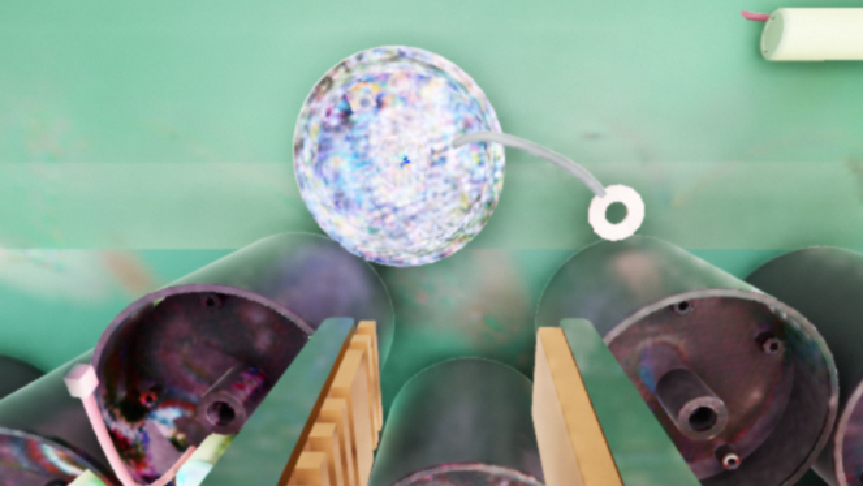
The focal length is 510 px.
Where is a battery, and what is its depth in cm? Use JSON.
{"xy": [855, 33], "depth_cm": 16.6}
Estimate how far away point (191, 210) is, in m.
0.208
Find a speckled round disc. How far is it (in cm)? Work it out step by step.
Location: (383, 140)
Edge pixels: (400, 265), (499, 123)
Size in the image = √((499 - 400)² + (265 - 123)²) = 173 px
Real size ≈ 6.0 cm
Depth = focal length × real size / size in the image = 510 × 6.0 / 173 = 17.7 cm
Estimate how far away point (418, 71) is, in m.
0.175
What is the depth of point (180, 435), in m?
0.167
